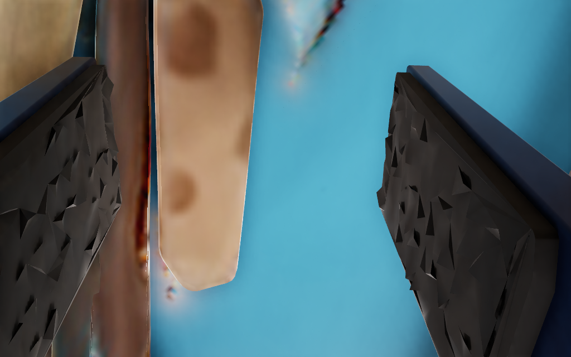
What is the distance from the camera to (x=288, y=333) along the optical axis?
0.429 feet

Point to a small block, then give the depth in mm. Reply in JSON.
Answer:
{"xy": [199, 120], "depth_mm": 100}

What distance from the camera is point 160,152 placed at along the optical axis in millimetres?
101

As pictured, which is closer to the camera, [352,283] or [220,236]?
[220,236]

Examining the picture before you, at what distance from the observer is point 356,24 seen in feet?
0.408

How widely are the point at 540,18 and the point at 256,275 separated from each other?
9.1 centimetres

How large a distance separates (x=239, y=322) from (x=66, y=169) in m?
0.074

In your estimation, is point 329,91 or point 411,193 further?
point 329,91

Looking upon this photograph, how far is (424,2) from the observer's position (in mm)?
125

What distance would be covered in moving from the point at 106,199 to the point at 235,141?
0.027m

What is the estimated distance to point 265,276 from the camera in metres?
0.129

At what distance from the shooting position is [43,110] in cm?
6.4

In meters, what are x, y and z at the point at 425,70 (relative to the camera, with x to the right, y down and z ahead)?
(0.022, -0.017, 0.084)

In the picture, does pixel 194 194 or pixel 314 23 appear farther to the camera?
pixel 314 23

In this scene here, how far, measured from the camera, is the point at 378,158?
128mm

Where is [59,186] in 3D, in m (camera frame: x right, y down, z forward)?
(-0.028, 0.001, 0.065)

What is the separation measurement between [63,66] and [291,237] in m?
0.068

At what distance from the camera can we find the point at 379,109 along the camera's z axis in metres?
0.127
